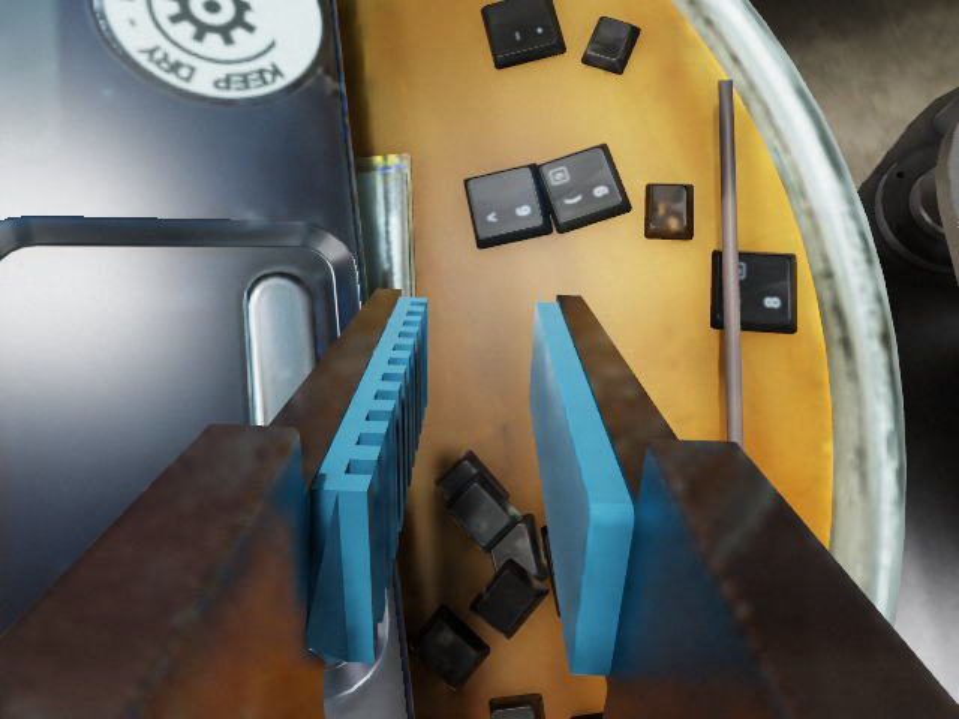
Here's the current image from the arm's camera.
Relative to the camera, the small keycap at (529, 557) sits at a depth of 123 mm.
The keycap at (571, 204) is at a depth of 137 mm.
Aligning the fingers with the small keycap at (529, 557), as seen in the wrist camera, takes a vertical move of 52 mm down.
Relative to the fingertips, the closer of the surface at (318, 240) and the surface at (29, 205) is the surface at (318, 240).
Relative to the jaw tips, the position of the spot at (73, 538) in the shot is lower.
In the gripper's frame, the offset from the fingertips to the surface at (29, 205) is 71 mm left, 18 mm up and 15 mm forward.
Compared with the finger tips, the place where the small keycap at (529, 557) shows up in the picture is lower.
